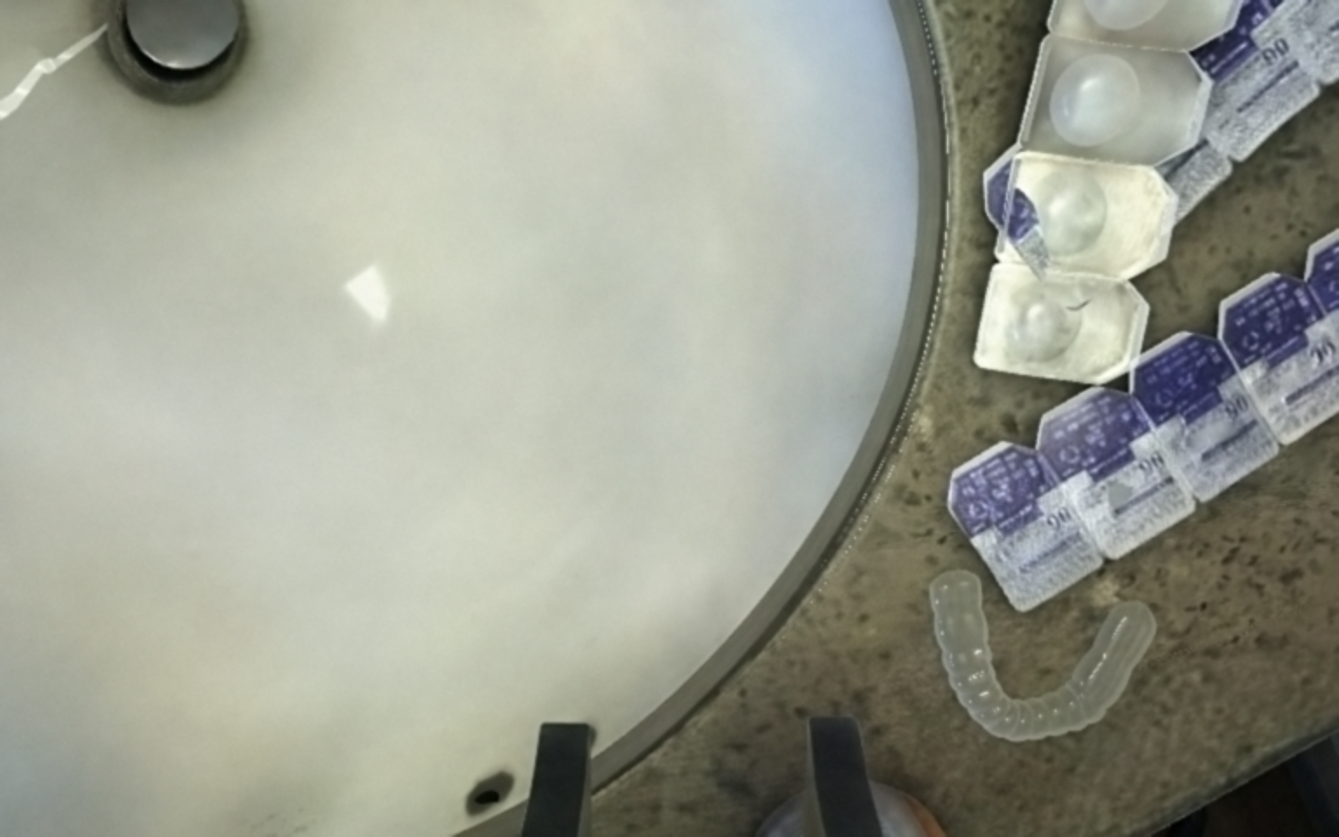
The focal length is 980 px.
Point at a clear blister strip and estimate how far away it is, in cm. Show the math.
Position in the image: (1104, 81)
Opposite edges: (1014, 156), (1178, 202)
Apparent size = √((1178 - 1014)² + (202 - 156)²) = 170 px
Physical size ≈ 4.5 cm
Depth = focal length · physical size / apparent size = 980 · 4.5 / 170 = 25.9 cm
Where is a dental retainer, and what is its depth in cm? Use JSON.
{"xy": [1019, 721], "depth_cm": 28.6}
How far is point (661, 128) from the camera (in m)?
0.371
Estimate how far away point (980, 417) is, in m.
0.278
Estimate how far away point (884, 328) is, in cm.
30.9
